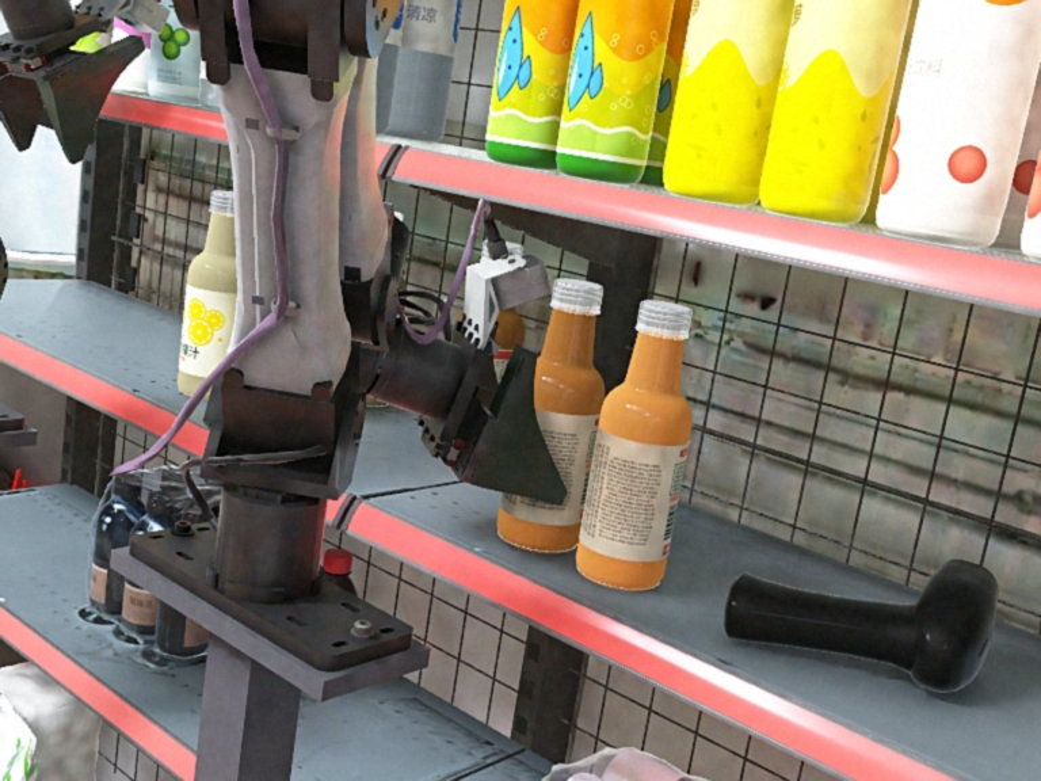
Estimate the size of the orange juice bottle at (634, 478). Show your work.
True size ≈ 18.4 cm
Edge pixels: (614, 588), (663, 328)
Size in pixels = √((663 - 614)² + (588 - 328)²) = 265 px
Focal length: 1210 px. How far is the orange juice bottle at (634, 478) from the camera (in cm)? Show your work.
Distance = focal length · true size / size in pixels = 1210 · 18.4 / 265 = 84.0 cm
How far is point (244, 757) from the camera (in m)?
0.728
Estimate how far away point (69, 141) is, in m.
1.051
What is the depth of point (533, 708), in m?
1.240
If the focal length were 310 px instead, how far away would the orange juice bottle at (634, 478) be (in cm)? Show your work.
Distance = focal length · true size / size in pixels = 310 · 18.4 / 265 = 21.5 cm
